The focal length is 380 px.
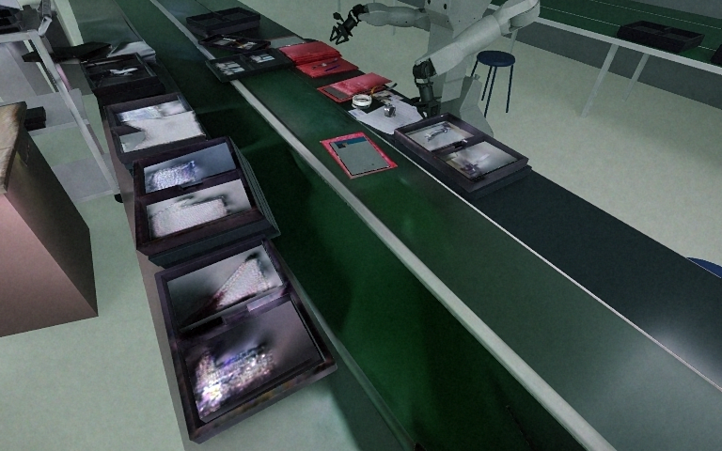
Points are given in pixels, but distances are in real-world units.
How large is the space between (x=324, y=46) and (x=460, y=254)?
1779mm

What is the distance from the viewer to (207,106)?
1.800m

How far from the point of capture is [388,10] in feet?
6.929

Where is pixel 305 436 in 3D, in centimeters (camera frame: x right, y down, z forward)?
(-10.9, 41.2, 73.7)

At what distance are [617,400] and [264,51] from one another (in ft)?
7.736

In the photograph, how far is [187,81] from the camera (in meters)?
2.021

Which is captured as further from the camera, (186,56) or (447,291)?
(186,56)

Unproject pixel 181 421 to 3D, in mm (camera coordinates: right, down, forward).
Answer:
(-359, 393, 758)

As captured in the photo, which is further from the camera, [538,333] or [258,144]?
[258,144]

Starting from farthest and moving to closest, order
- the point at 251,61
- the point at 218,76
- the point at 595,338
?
the point at 251,61, the point at 218,76, the point at 595,338

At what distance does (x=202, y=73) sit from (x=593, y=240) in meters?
2.055

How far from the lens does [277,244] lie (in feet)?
3.696

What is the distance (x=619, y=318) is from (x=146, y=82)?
2.090 m

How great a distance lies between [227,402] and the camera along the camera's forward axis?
0.722 metres

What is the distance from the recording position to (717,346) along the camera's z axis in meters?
0.888

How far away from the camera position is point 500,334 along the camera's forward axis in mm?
907

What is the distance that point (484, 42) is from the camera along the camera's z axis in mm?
1466

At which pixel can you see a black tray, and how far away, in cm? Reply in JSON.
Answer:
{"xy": [218, 41], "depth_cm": 246.1}
